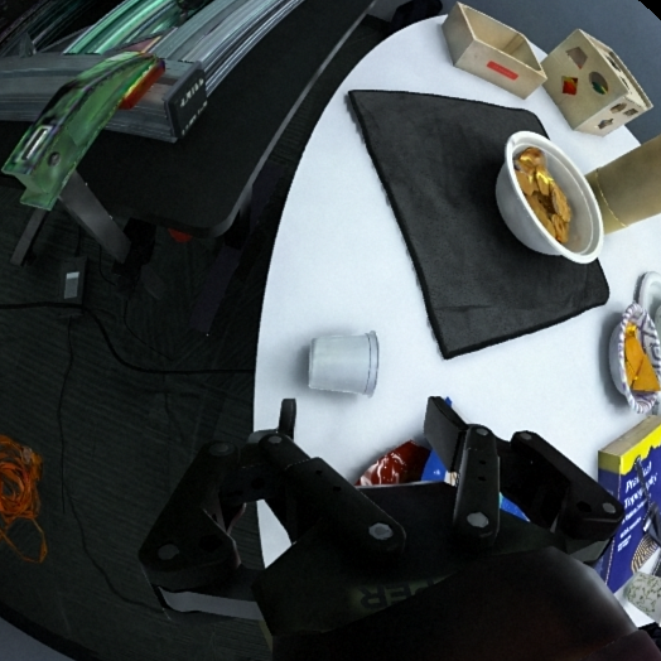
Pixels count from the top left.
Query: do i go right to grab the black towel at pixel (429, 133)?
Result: Yes.
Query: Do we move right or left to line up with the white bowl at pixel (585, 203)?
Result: Easy: right.
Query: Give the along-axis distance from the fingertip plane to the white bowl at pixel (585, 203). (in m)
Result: 0.160 meters in the pointing direction.
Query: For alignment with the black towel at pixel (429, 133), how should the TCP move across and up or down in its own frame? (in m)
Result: Move the gripper 0.111 meters to the right and 0.223 meters up.
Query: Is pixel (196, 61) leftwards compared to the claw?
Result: Yes.
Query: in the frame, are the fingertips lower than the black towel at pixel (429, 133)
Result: Yes.
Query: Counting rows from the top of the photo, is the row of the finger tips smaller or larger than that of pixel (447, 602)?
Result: The row number is smaller for the finger tips.
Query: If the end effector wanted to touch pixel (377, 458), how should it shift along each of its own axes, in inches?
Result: The hand-frame displacement from the fingertips to pixel (377, 458) is 1.3 inches to the right, 3.4 inches down and 3.2 inches forward.
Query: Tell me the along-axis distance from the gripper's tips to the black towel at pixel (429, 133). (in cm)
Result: Close to 20.8 centimeters.
